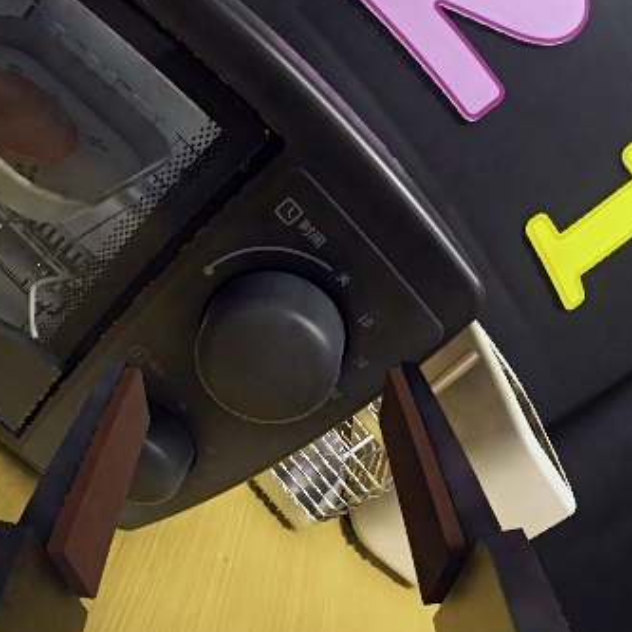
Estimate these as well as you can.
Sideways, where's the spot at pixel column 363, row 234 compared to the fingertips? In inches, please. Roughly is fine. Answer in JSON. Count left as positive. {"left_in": -1}
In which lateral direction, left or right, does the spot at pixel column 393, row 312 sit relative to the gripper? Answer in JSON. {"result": "right"}
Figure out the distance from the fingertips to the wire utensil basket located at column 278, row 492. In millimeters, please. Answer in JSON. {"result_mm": 207}
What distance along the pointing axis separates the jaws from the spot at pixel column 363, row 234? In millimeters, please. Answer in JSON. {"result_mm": 23}
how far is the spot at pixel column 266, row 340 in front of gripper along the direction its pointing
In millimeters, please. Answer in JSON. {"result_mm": 8}
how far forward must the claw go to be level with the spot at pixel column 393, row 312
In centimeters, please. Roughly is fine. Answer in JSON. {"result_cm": 2}
